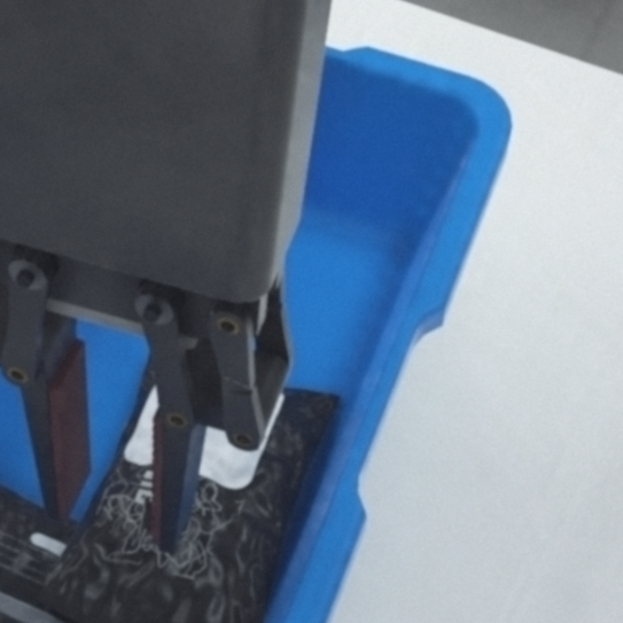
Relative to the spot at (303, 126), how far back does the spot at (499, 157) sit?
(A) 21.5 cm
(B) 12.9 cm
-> (A)
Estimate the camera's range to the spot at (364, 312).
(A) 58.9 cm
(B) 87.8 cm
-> (A)
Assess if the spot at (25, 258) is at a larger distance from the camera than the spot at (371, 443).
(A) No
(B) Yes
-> (A)
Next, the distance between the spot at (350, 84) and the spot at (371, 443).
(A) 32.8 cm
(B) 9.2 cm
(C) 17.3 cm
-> (C)
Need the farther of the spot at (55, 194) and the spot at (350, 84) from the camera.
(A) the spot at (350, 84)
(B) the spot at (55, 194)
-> (A)
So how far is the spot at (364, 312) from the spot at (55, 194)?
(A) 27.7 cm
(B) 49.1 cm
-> (A)
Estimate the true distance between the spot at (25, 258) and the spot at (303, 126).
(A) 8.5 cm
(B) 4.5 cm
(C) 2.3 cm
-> (A)
